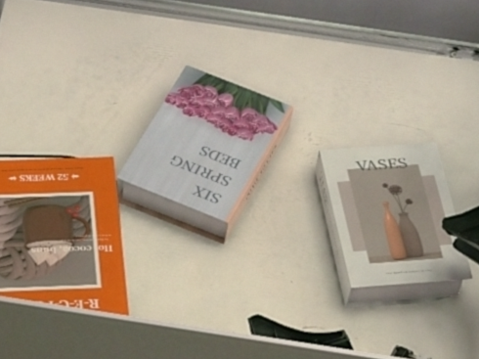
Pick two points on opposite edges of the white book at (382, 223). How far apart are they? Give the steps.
Physical size ≈ 16.2 cm
Edges: (329, 236), (453, 208)
Apparent size = √((453 − 329)² + (236 − 208)²) = 127 px
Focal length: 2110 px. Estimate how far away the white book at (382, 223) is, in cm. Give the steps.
Depth = focal length × physical size ÷ apparent size = 2110 × 16.2 ÷ 127 = 269.1 cm
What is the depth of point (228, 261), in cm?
267.7
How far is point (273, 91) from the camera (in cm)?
286.2
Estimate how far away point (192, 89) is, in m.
2.797
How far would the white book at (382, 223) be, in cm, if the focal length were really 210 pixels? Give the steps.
Depth = focal length × physical size ÷ apparent size = 210 × 16.2 ÷ 127 = 26.8 cm
